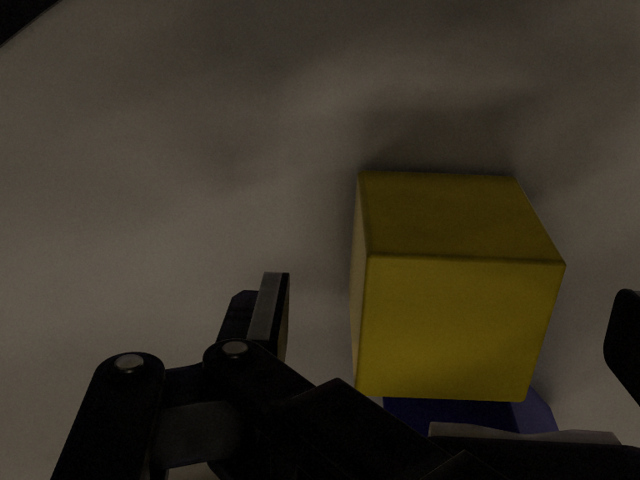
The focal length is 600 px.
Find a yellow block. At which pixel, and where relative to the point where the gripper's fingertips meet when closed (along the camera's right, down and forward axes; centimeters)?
(427,239), offset (-0.7, -1.4, -1.9)

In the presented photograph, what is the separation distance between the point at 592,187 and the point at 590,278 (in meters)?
0.037

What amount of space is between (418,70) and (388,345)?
0.078 meters

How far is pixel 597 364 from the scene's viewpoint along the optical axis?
0.231 m

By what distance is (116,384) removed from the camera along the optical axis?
10.3 cm

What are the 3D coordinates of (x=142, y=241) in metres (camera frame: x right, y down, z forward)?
(-0.060, 0.000, 0.204)

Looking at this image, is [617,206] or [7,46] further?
[617,206]

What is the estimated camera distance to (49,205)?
197 mm

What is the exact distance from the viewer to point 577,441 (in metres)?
0.098

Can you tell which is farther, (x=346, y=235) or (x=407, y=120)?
(x=346, y=235)

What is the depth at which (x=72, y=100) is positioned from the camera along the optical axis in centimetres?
17.7

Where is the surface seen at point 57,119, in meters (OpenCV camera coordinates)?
(-0.079, -0.036, 0.180)

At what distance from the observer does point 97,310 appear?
0.221m

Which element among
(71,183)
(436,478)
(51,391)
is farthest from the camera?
(51,391)

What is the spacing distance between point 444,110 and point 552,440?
106 mm

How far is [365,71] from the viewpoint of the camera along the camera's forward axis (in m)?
0.171

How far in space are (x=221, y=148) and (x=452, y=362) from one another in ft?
0.305

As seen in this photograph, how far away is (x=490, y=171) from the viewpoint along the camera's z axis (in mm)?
187
